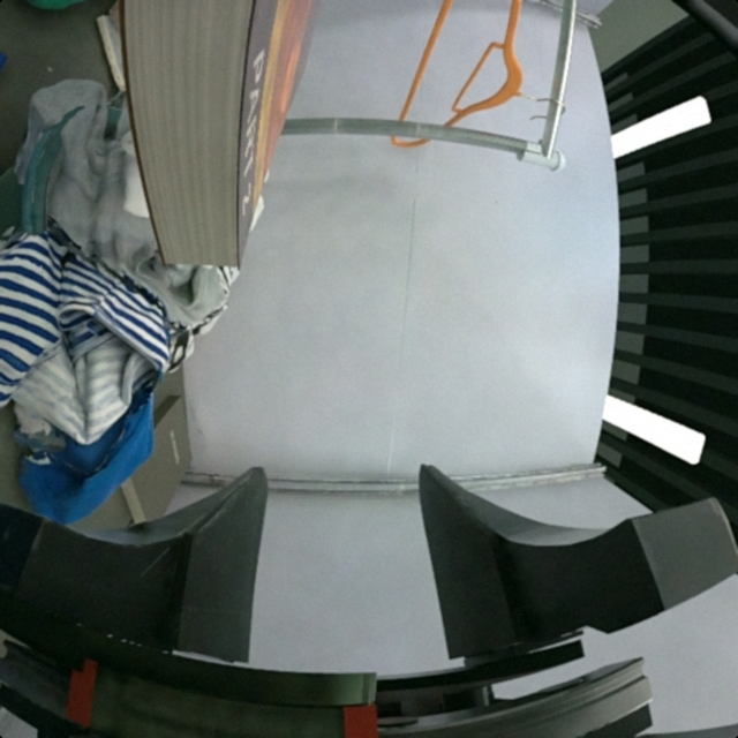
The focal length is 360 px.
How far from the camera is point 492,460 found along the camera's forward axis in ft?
2.346

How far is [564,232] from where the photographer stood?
25.24 inches

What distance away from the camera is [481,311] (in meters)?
0.654

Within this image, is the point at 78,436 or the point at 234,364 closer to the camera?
the point at 78,436

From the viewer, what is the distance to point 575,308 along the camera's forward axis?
2.211 ft

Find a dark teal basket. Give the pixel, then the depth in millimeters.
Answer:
(32, 219), 127 millimeters

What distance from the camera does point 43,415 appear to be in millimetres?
180

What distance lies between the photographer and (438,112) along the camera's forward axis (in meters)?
0.572

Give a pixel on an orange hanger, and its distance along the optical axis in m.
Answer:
(514, 87), 0.331 m

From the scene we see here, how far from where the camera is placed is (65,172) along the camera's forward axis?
0.147 m

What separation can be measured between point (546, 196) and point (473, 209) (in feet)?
0.586

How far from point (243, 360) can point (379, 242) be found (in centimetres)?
32.4

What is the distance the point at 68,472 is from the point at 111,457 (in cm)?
4.1

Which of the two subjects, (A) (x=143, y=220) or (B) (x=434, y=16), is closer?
(A) (x=143, y=220)

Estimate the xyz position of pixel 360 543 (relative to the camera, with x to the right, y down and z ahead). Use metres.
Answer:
(-0.013, 0.268, 0.506)

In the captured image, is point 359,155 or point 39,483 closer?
point 39,483

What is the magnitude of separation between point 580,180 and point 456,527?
0.833m

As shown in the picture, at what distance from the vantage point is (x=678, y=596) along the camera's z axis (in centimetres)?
2.4

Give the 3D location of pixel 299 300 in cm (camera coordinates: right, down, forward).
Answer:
(-12.3, -12.1, 61.6)
